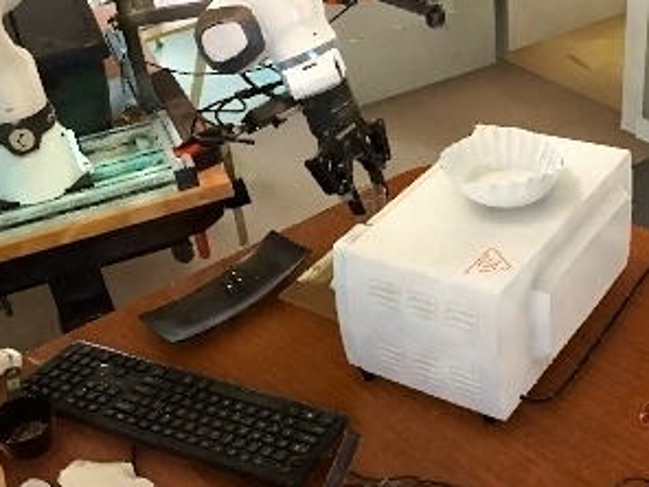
(1) what is distance of the white toaster oven at pixel [419, 268] to the camera
(Unit: mm)
Solution: 1029 millimetres
(2) How far from the camera would you say the black keyboard at pixel [152, 402] is, in mm?
Solution: 1183 millimetres
(3) What is the depth value of pixel [84, 470], in mm?
Solution: 1085 millimetres
(4) In this picture, how far from the camera is the black round container at pixel [7, 417], in mm?
Solution: 1192 millimetres
(5) Please report the distance between the lens and pixel [36, 108]. (Unit: mm)
Solution: 1518 millimetres
